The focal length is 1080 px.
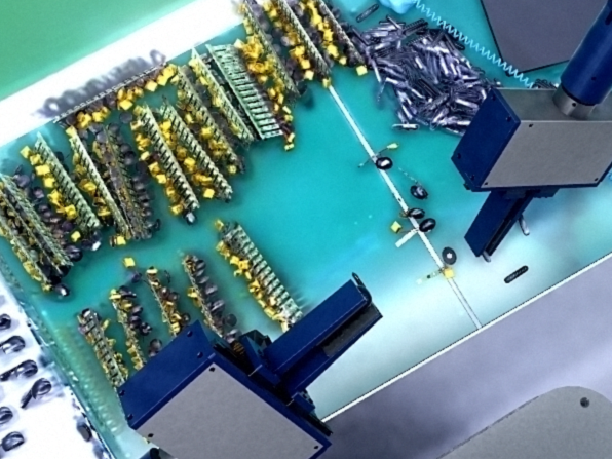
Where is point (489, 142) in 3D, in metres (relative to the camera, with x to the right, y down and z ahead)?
(0.157, -0.075, 0.918)

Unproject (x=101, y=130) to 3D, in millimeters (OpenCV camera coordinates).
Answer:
(-209, -100, 1107)

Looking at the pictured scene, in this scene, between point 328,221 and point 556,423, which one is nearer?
point 328,221

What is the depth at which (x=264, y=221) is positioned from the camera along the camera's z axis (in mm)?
1085

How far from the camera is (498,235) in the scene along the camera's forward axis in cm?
103.5

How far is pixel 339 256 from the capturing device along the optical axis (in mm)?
1077

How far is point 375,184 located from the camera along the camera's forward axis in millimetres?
1096

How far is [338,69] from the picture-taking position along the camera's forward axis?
3.696 feet

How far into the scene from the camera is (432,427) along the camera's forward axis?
5.731 feet

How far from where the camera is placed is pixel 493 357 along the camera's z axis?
1.776 meters

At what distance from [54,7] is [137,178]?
21.5cm

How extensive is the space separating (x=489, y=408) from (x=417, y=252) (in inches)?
29.63

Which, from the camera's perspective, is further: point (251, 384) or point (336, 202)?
point (336, 202)

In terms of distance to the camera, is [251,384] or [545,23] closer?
[251,384]

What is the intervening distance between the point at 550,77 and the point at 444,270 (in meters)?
0.240

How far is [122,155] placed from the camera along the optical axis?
1093mm

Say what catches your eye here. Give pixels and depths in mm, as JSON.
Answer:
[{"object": "circuit strip", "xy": [178, 176], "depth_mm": 1072}]

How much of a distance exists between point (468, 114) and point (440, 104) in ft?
0.104
